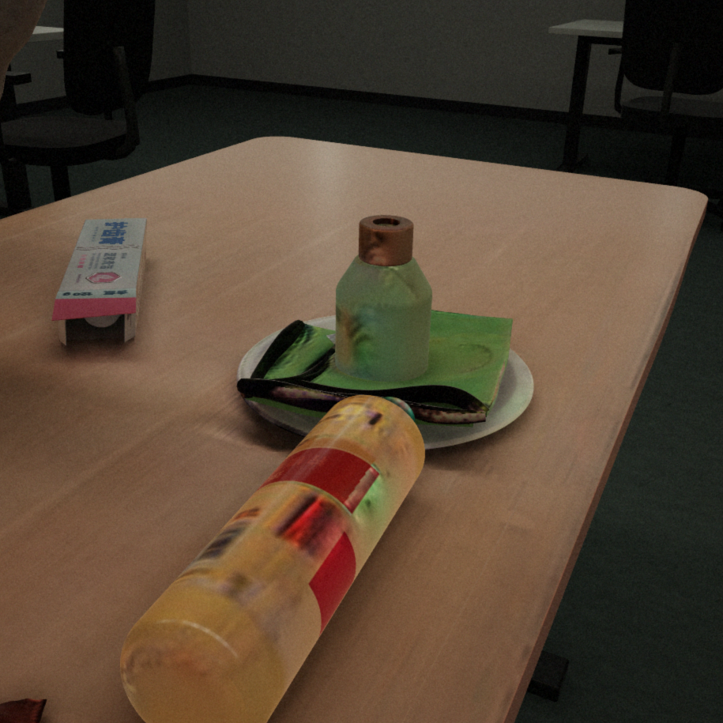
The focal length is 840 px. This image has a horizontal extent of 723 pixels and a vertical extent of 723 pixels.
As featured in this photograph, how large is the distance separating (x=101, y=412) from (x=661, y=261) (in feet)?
1.906

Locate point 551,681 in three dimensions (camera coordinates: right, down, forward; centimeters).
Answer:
(29.1, 49.2, 129.3)

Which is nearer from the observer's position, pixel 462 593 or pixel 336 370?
pixel 462 593

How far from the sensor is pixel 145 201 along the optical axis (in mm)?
1014

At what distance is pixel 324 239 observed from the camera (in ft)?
2.939

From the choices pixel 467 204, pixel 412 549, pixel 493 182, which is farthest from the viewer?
pixel 493 182

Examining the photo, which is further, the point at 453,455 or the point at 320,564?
the point at 453,455

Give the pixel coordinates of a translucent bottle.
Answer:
(373,341)

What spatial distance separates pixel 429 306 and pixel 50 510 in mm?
261

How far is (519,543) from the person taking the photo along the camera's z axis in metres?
0.441

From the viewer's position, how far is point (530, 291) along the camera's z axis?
2.536 feet

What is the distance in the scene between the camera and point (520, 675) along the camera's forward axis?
0.360m

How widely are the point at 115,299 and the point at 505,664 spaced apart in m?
0.396

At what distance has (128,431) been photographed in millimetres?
535

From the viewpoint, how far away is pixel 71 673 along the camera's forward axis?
0.357 meters

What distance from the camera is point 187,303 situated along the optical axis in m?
0.727

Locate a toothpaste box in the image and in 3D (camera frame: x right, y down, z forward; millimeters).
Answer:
[94, 265], at (-216, -78, 687)

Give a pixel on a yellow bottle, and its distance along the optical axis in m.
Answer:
[241,670], 0.295 m

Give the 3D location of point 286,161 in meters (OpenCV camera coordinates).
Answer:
(-0.109, -0.290, 1.221)

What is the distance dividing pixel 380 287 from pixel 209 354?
0.553 ft
